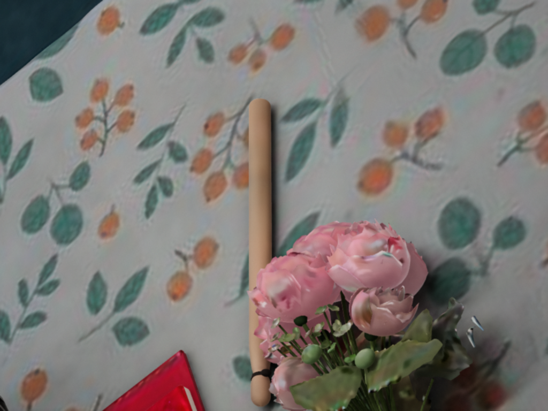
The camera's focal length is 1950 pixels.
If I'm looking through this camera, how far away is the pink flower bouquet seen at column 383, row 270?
3.8 feet
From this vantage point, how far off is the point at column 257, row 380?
4.1 feet
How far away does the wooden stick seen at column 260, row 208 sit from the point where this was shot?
4.3 feet
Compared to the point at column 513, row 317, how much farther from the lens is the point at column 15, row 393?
0.8 feet
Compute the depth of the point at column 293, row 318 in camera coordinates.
3.9 feet
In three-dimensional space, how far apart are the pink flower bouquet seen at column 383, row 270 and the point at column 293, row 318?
0.2 feet
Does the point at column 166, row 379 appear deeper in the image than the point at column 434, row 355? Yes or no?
yes
